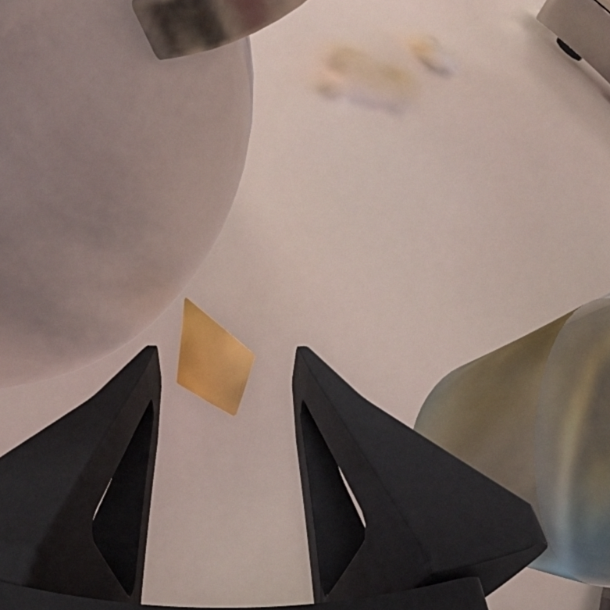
The actual distance between the silver metal pot near (37, 211) and point (143, 352) is close to 6.5 cm.
The actual distance between point (244, 356) and point (318, 458) is close to 3.7 cm.
The actual distance between point (144, 547) and point (142, 535) is close to 0.5 cm.
The actual distance between point (140, 397) and point (317, 433) is close to 4.4 cm.
In camera coordinates, the silver metal pot near (37, 211) has a depth of 3.9 cm.
The scene depth at point (318, 458) is 10.0 cm.
The distance from the camera to point (244, 356) comes out to 12.0 cm.
The camera is separated from point (143, 352) by 9.9 cm.
